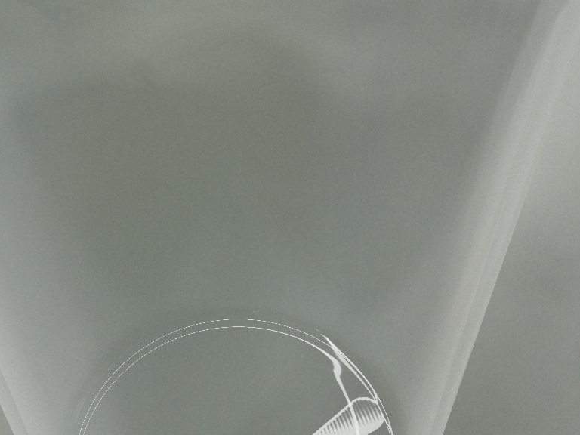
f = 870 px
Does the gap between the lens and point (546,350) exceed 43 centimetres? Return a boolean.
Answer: false
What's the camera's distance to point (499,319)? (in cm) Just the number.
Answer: 20.8
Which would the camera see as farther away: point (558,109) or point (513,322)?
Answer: point (558,109)
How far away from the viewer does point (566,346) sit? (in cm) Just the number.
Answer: 20.4
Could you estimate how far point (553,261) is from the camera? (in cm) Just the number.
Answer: 22.0
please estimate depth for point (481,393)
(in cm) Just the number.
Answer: 19.5
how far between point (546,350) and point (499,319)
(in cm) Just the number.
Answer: 1.3
